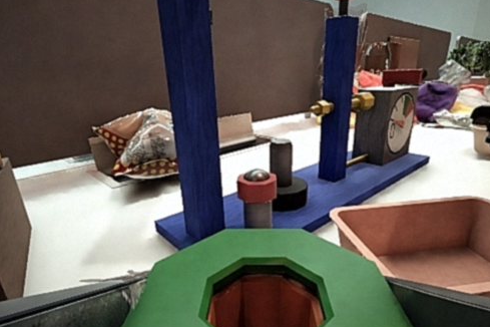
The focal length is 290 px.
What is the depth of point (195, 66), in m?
0.207
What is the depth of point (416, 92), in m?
0.453
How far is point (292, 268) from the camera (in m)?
0.081
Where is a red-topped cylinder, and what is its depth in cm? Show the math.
Location: (249, 191)
Edge pixels: (239, 198), (274, 198)
Apparent size = 274 - 239 = 35 px
Actual size ≈ 2.9 cm
Depth = focal length × actual size / apparent size = 290 × 2.9 / 35 = 24.0 cm
